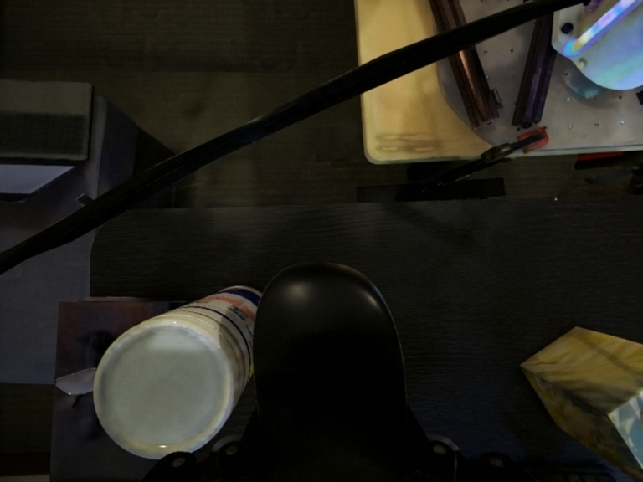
Lateral offset direction of the glasses @ [72, 384] relative to the TCP: left or right? Reply in plain English.
=> Left.
I'm trying to aim at the point at [114, 458] — tell me the sideways and up/down shift. Reply in plain English.
=> The move is 0.277 metres left and 0.171 metres down.
Compared with the jaws, is the white cylindrical container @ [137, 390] on the left or the right? Reply in plain English.
=> Confirmed: left.
So how far away from us is the white cylindrical container in this picture? Reply in plain English.
=> Depth: 0.206 metres.
Along the line the hand is pointing, how far ahead of the fingertips does the point at [129, 234] lie? Reply in plain English.
=> Approximately 0.248 metres.
fingers to the point at [614, 443] how far
Reply in plain English.
=> Looks like 0.390 metres.
